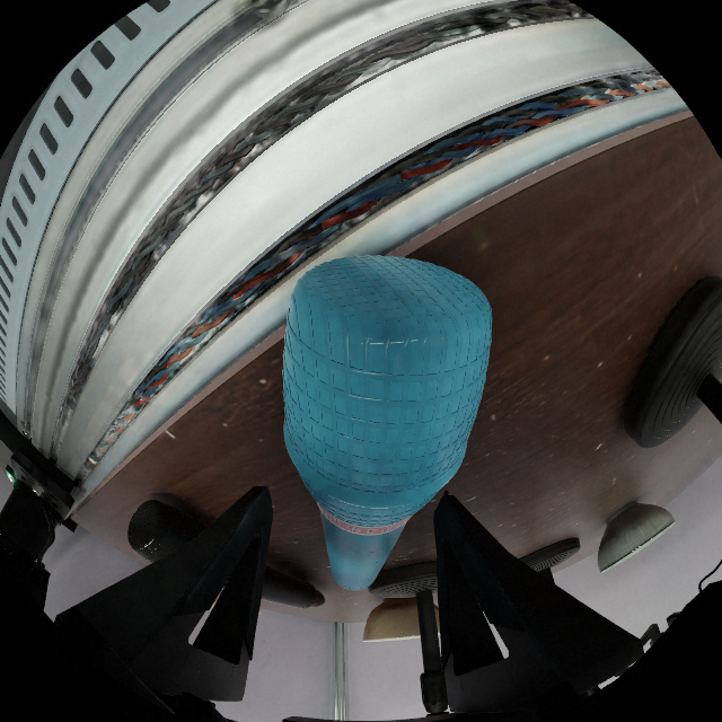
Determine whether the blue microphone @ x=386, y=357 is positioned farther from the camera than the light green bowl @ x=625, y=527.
nope

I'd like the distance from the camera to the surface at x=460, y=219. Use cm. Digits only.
7.1

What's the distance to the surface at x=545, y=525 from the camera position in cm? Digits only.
19.2

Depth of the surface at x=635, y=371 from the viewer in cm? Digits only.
9.9

